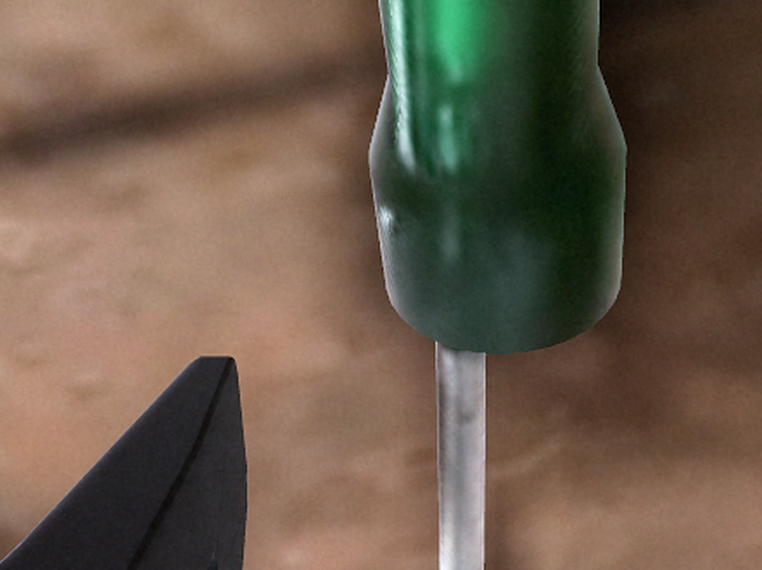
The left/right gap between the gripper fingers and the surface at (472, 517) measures 0.5 centimeters to the left.
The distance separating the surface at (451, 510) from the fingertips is 2.1 centimeters.
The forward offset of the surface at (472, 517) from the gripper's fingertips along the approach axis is 0.7 centimeters.
